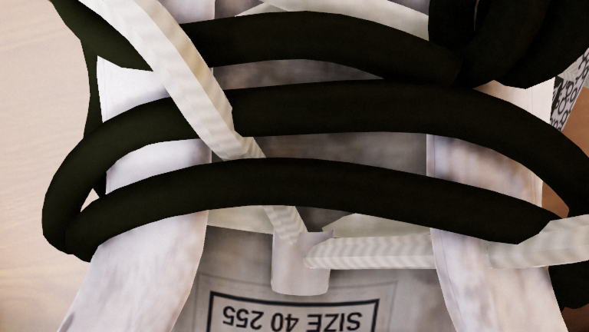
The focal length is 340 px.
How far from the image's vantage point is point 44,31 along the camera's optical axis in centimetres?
13.8

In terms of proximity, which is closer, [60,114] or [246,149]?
[246,149]

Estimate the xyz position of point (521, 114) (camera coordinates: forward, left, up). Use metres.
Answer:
(0.033, -0.022, 0.005)

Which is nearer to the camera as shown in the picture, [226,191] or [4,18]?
[226,191]

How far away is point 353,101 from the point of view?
30mm

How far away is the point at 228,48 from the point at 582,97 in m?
0.177

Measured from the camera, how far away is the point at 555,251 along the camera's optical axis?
3.2 cm

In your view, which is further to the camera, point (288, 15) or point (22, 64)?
point (22, 64)

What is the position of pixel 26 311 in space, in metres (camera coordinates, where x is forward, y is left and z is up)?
(0.243, 0.189, -0.103)

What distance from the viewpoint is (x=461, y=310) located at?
0.116ft

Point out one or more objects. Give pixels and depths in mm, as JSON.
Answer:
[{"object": "white shoelace", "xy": [177, 72], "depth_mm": 27}]

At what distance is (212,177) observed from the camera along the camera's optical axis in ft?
0.109

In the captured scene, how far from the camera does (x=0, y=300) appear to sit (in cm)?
23.6

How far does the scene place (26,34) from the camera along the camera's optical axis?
13.9cm

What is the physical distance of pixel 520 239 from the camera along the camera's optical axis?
0.033 metres

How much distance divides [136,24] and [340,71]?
29 mm

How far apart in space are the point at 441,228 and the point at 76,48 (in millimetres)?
159
